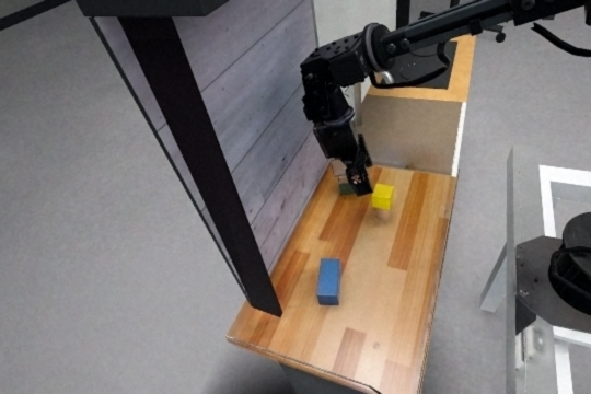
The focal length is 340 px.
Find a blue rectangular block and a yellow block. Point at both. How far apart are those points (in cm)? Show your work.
Blue rectangular block: at (325, 289), depth: about 47.1 cm
Yellow block: at (380, 196), depth: about 53.9 cm
Offset across the image: about 15.4 cm
Depth offset = 53.9 - 47.1 = 6.8 cm
Distance = sqrt(offset across the image^2 + depth offset^2) = sqrt(15.4^2 + 6.8^2) = 16.8 cm
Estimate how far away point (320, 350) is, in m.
0.443
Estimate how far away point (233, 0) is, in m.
0.339
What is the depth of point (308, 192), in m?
0.618
